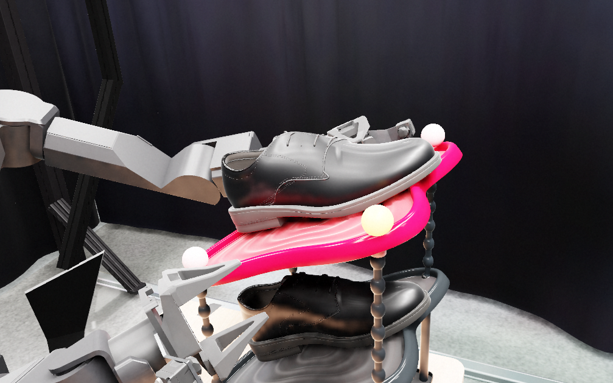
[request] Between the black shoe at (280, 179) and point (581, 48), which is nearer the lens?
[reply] The black shoe at (280, 179)
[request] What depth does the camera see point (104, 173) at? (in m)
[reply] Roughly 1.06 m
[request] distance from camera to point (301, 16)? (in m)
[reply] Roughly 2.02 m
